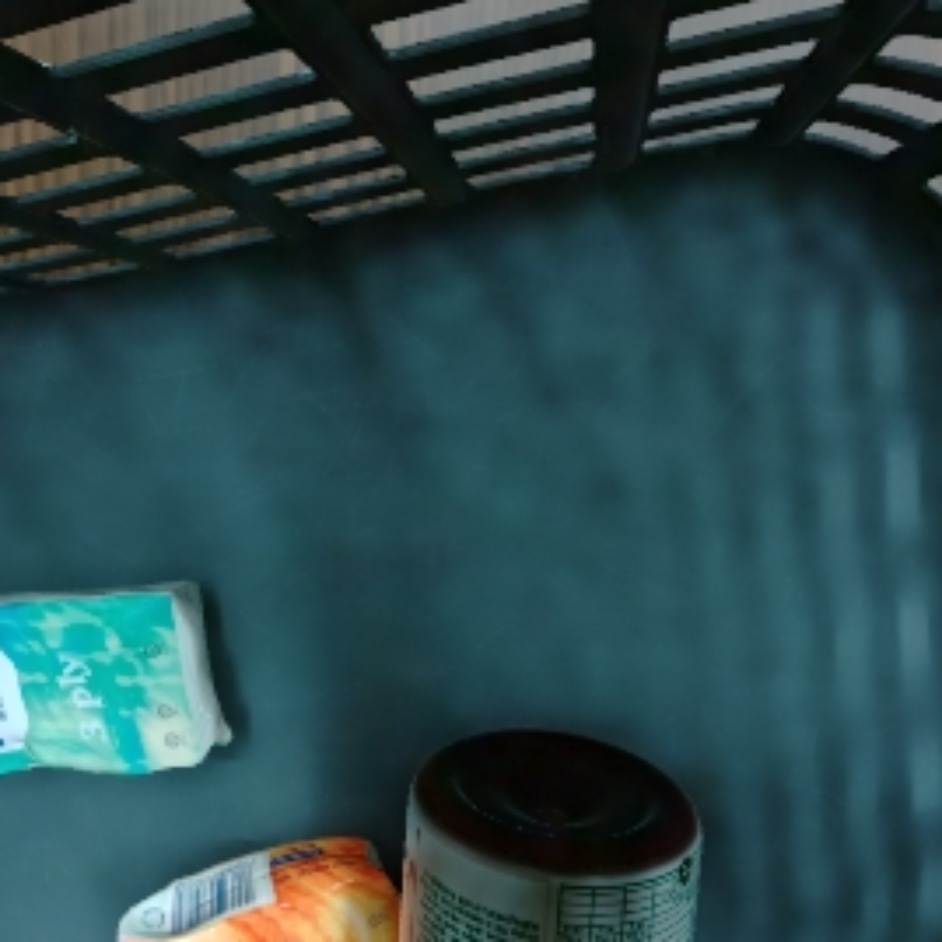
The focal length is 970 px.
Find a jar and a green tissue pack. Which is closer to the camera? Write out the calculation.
Jar: pixel (513, 901), depth ≈ 19.7 cm
Green tissue pack: pixel (120, 709), depth ≈ 25.8 cm
Depths: 19.7 < 25.8
Closer: jar
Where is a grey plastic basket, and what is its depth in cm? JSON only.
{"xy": [604, 365], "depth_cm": 23.4}
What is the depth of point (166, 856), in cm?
29.5
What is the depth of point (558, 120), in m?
0.167
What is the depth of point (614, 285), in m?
0.230
